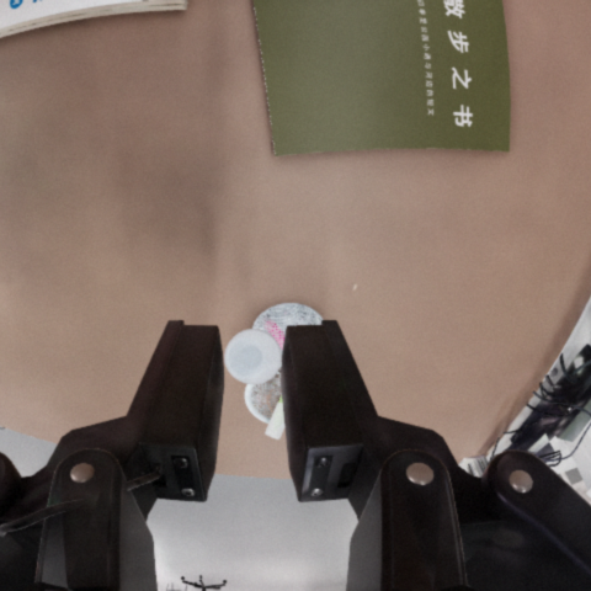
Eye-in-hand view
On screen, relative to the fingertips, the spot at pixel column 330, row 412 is lower.
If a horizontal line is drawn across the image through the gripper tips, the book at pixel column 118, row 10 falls above it.
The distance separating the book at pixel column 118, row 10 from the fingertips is 0.299 m.
